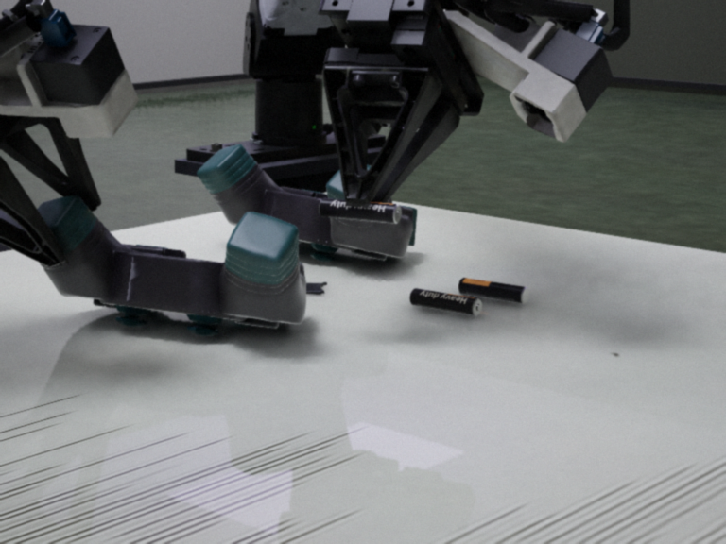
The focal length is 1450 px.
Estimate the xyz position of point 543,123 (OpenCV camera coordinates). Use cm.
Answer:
(9.4, -7.8, 76.1)

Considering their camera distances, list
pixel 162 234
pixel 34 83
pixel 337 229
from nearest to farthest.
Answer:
pixel 34 83, pixel 337 229, pixel 162 234

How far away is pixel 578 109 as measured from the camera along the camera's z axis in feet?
2.43

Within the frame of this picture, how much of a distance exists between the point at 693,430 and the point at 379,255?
350 millimetres

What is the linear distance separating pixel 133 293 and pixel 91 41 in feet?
0.51

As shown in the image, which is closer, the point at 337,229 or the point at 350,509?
the point at 350,509

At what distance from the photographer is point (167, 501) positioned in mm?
549

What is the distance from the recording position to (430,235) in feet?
3.42

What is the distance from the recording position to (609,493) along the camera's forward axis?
1.831ft

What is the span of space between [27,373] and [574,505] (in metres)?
0.30

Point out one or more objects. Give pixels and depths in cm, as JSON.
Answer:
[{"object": "u-shaped gadget", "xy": [148, 274], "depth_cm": 76.9}, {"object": "black battery", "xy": [374, 212], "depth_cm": 74.7}]

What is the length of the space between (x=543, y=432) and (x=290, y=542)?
15.7 centimetres

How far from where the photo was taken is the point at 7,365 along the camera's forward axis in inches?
28.50

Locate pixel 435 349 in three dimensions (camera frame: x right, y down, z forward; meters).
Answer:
(0.037, 0.040, 0.752)

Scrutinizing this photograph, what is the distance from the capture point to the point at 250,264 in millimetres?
725

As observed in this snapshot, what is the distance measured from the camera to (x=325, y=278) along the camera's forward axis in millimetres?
911

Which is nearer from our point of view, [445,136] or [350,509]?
[350,509]

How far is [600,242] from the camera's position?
1.02 m
